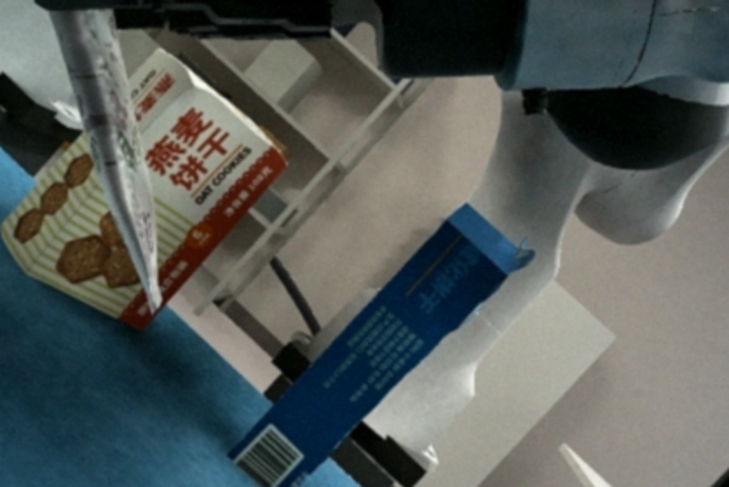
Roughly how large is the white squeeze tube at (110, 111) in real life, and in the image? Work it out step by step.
True size ≈ 9.8 cm
Endpoints: (80, 10), (156, 263)
Size in the image = √((156 - 80)² + (263 - 10)²) = 264 px
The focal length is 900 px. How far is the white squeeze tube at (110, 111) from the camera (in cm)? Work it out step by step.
Distance = focal length × true size / size in the image = 900 × 9.8 / 264 = 33.4 cm
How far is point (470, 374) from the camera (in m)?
0.838
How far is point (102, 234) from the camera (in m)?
0.532
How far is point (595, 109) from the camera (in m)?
0.447
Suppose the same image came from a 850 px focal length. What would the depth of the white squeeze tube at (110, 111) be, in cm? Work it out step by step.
Distance = focal length × true size / size in the image = 850 × 9.8 / 264 = 31.6 cm
